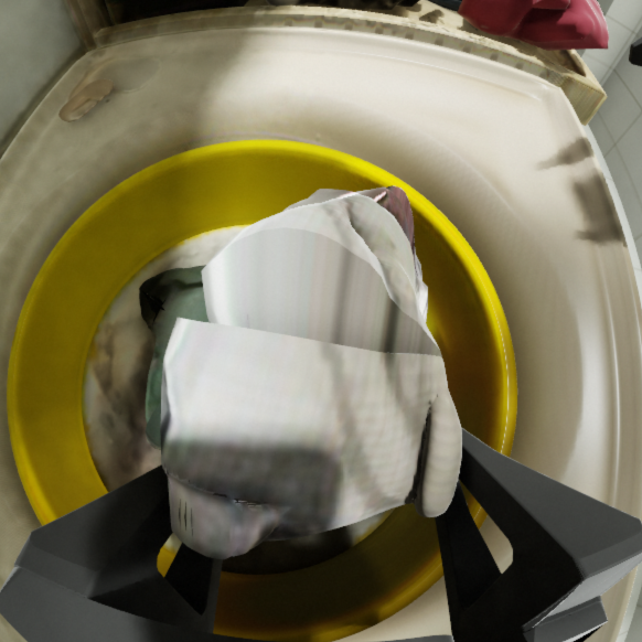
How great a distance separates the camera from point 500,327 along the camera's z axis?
0.191 meters

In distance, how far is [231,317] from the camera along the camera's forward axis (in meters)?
0.097

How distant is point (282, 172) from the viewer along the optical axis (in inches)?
9.77

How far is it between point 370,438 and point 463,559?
52 mm

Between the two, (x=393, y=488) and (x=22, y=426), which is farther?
(x=22, y=426)

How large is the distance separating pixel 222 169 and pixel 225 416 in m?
0.232

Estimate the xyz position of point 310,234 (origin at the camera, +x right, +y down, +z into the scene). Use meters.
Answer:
(-0.003, -0.021, 0.081)

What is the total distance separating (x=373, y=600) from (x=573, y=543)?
16.6 cm

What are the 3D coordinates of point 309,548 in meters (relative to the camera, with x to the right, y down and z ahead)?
(-0.009, 0.159, 0.210)

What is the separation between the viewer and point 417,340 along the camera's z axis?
0.090 metres

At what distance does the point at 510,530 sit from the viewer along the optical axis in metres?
0.052

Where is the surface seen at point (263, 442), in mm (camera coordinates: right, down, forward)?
(-11, 22, 61)

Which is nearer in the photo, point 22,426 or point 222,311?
point 222,311

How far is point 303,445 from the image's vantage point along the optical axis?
2.45 inches

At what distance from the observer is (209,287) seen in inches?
3.66

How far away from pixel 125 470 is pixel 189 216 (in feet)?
0.683

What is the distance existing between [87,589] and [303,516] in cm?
4.4

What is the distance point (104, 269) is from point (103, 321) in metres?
0.044

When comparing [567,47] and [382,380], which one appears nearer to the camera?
[382,380]

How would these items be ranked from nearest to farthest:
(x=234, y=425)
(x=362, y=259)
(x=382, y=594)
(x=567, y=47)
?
(x=234, y=425)
(x=362, y=259)
(x=382, y=594)
(x=567, y=47)

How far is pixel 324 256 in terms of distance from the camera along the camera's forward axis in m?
0.083

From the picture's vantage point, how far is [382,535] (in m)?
0.206

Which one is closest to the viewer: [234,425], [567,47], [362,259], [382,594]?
[234,425]
